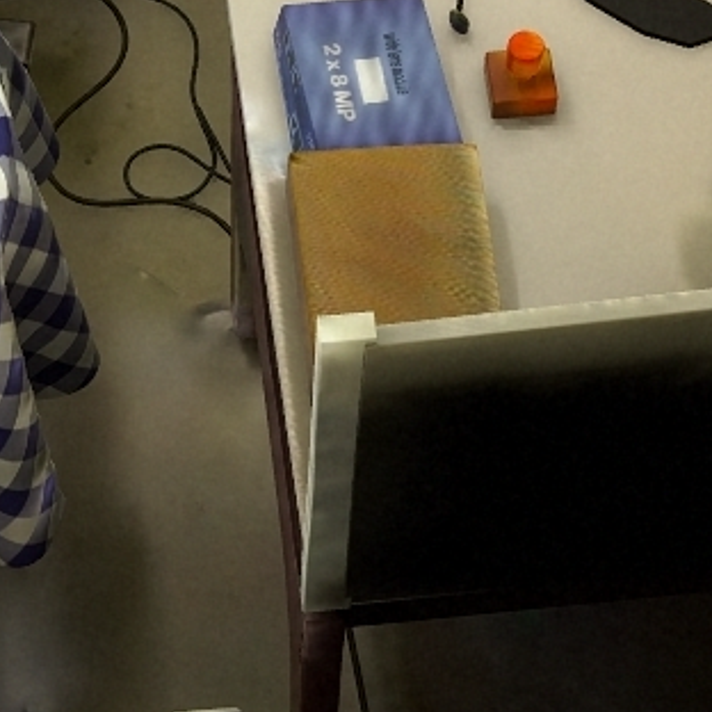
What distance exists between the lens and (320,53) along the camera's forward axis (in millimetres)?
3256

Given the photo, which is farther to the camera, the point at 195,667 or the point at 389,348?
the point at 195,667

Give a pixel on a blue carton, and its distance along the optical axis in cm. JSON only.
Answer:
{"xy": [393, 62], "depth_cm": 325.4}

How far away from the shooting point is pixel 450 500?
2.84 m

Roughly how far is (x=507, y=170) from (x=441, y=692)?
0.80m

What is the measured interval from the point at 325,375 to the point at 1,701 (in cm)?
131.1

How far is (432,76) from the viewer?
324.8 centimetres

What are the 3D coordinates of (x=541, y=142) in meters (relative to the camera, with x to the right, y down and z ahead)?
(0.197, -0.226, 3.291)

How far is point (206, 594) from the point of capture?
3.85 m

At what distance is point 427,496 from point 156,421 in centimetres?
117.6

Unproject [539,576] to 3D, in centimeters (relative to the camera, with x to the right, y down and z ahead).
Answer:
(17.9, 21.4, 302.6)

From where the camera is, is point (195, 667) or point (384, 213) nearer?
point (384, 213)

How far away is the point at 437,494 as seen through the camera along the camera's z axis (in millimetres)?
2822

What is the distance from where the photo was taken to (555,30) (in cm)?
335.7

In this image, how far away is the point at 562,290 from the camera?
320.9 cm

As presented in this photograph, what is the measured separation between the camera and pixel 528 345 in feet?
8.47

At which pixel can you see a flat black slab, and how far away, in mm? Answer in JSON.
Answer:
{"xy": [688, 23], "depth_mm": 3357}

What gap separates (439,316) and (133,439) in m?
0.92
